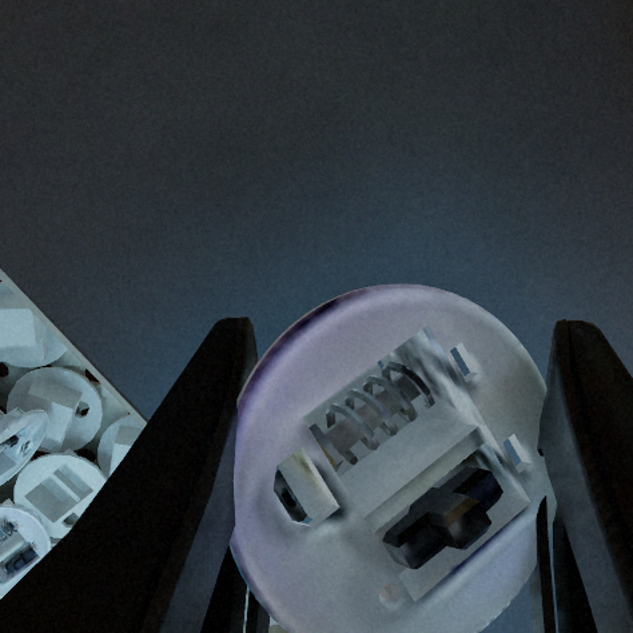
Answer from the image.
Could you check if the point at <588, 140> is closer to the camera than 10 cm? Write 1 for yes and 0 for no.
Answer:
0
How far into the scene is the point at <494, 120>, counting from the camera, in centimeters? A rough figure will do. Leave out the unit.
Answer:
17
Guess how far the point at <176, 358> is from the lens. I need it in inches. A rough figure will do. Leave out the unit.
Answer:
7
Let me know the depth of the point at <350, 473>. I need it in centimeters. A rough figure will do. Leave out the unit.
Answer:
11
